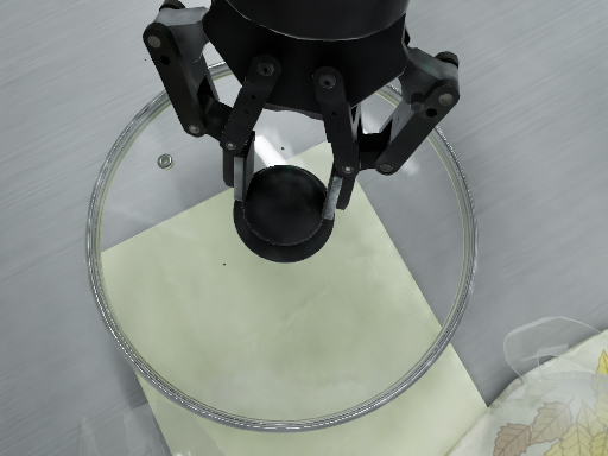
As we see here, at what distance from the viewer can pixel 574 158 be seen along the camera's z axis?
0.424m

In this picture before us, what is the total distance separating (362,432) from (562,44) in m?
0.353

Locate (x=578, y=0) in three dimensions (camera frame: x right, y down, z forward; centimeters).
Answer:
(23.5, -19.5, 45.5)

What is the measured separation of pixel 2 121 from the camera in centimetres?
42.1

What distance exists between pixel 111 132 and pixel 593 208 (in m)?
0.383

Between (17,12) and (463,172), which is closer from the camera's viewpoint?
(463,172)

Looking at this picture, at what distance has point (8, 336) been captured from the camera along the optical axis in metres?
0.385

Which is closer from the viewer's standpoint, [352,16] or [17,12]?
[352,16]

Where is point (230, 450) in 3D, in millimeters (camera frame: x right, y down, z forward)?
(-51, 155, 369)

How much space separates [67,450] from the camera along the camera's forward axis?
14.55 inches

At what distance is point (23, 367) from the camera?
1.250 ft

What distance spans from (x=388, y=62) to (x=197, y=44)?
0.263 feet

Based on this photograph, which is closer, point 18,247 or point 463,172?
point 463,172

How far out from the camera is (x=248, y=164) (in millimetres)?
279

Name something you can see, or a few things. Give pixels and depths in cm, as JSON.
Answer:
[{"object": "patterned cloth", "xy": [474, 432], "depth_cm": 37.1}]

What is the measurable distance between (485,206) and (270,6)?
289 millimetres

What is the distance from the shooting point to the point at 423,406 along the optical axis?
37.8 centimetres

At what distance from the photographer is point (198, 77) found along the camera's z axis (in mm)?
247
